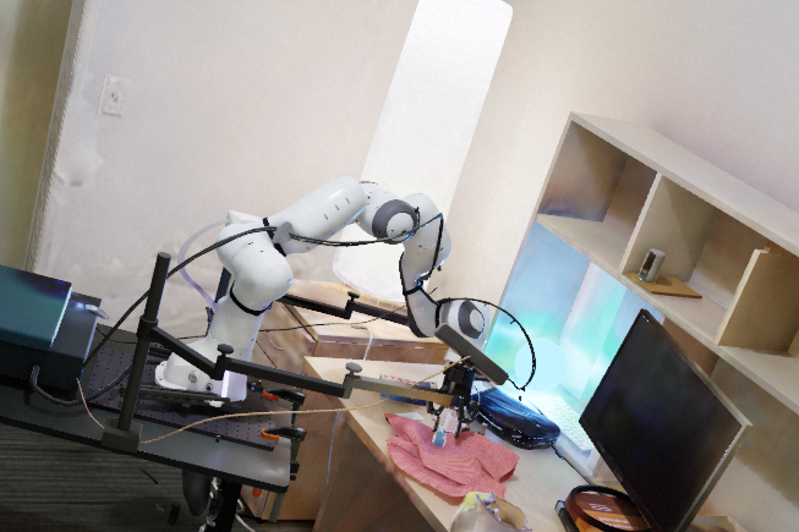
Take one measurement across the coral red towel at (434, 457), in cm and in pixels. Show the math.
Physical span ≈ 32.0 cm
Opposite edges: (387, 447), (512, 475)
Span in the image = √((512 - 387)² + (475 - 447)²) = 128 px
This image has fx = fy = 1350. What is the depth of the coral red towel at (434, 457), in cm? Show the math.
Depth = focal length · physical span / span in the image = 1350 · 32.0 / 128 = 337.5 cm
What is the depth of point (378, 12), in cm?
415.0
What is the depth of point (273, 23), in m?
4.050
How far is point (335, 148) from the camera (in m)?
4.349
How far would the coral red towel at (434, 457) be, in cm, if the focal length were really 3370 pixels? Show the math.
Depth = focal length · physical span / span in the image = 3370 · 32.0 / 128 = 842.5 cm
